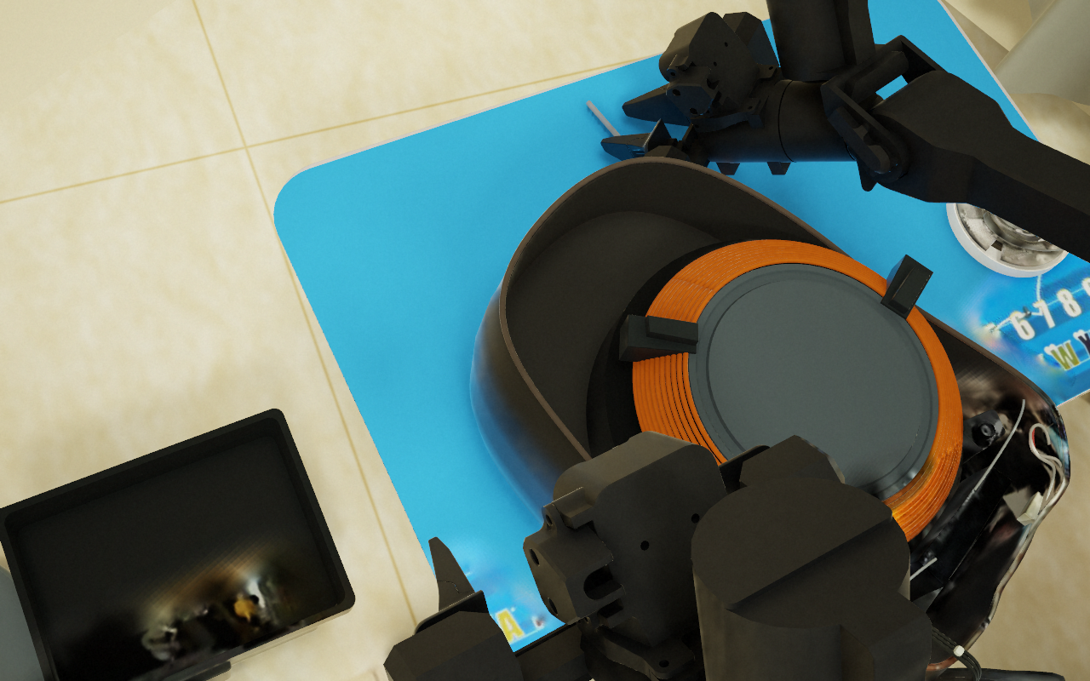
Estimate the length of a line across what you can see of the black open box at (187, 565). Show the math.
Physical size ≈ 22.1 cm
Edge pixels: (28, 625), (323, 516)
Apparent size = sqrt((323 - 28)^2 + (625 - 516)^2) = 314 px
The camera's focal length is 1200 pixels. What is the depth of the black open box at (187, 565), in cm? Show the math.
Distance = focal length * physical size / apparent size = 1200 * 22.1 / 314 = 84.5 cm
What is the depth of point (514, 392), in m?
0.67
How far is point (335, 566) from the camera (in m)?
0.91
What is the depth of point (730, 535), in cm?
32.5
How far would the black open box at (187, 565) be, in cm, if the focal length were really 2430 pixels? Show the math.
Distance = focal length * physical size / apparent size = 2430 * 22.1 / 314 = 171.0 cm
